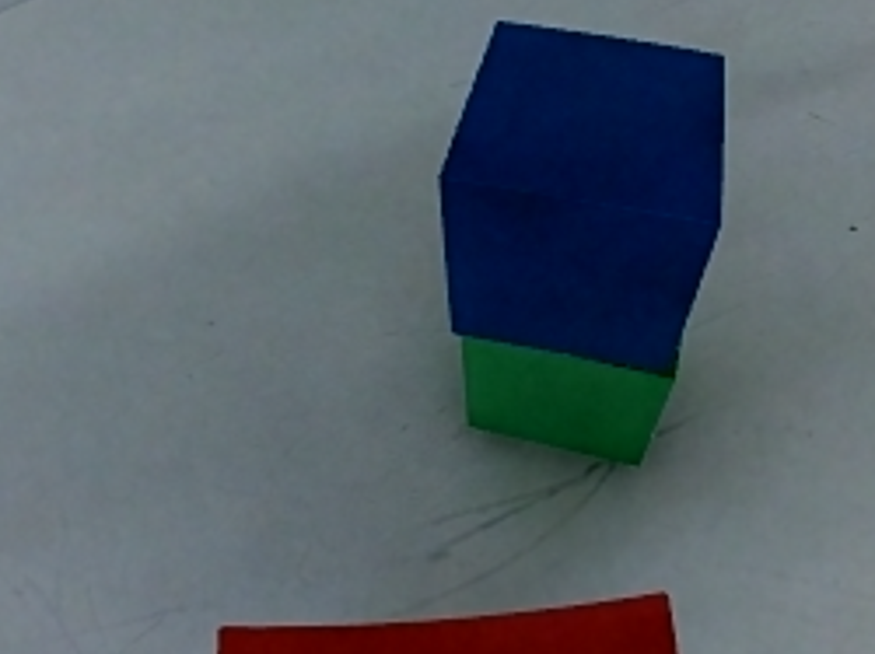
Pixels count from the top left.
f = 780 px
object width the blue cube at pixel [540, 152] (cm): 5
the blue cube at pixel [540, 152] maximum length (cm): 7
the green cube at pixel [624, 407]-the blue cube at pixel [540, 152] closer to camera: blue cube
